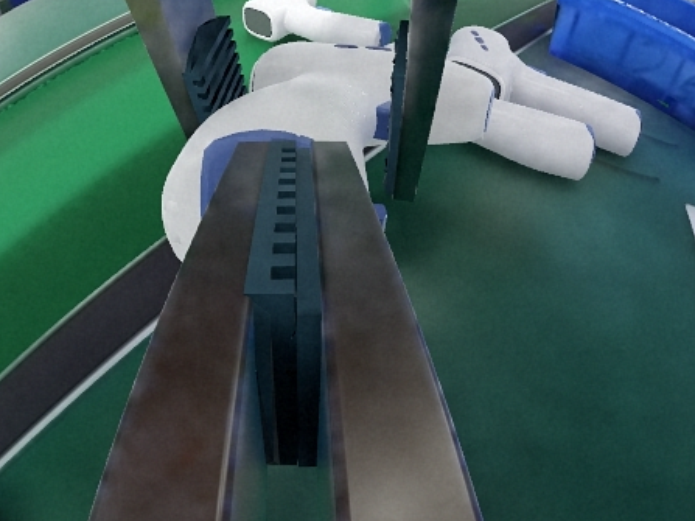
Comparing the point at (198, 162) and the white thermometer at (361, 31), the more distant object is the white thermometer at (361, 31).
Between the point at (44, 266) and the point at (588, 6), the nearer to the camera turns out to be the point at (44, 266).
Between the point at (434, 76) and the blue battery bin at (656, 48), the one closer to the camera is the point at (434, 76).
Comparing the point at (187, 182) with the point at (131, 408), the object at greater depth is the point at (187, 182).
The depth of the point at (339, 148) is 0.068 meters.
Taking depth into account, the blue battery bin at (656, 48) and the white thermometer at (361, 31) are 0.246 meters apart.
